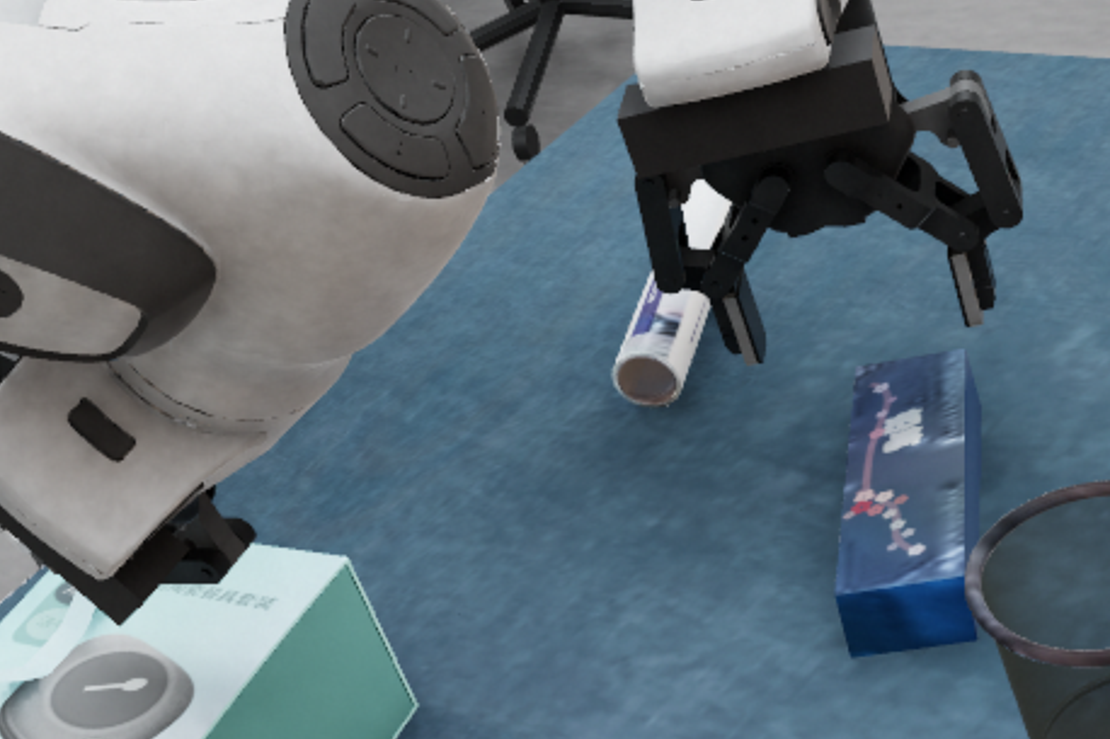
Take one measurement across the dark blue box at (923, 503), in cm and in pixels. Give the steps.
Actual size ≈ 5.7 cm
Edge pixels: (843, 502), (978, 505)
Size in pixels = √((978 − 843)² + (505 − 502)²) = 135 px
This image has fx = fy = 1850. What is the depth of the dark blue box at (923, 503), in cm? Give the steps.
Depth = focal length × actual size ÷ size in pixels = 1850 × 5.7 ÷ 135 = 78.1 cm
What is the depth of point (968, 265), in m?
0.736
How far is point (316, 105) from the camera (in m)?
0.456
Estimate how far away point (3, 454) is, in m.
0.551
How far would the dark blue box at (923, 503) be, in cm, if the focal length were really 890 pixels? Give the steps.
Depth = focal length × actual size ÷ size in pixels = 890 × 5.7 ÷ 135 = 37.6 cm
